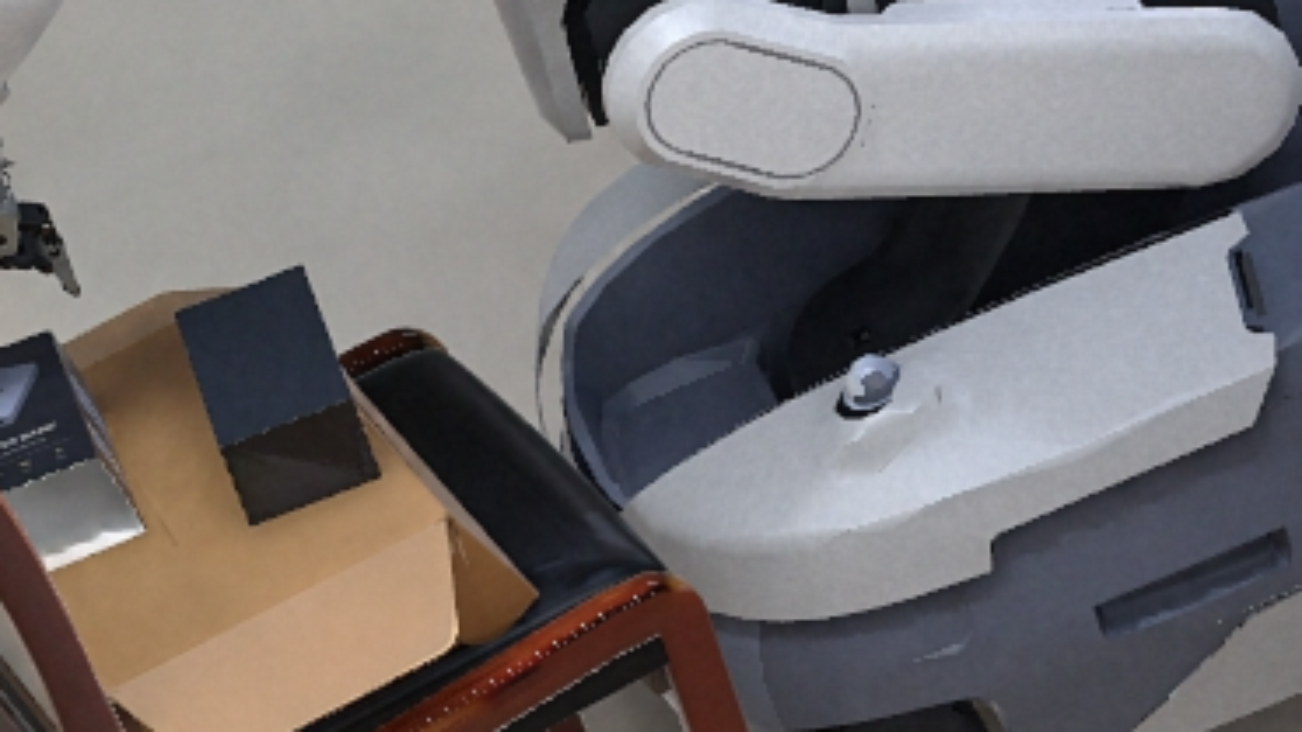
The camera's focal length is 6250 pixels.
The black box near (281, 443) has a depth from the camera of 417 centimetres.
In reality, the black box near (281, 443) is 9 centimetres wide.
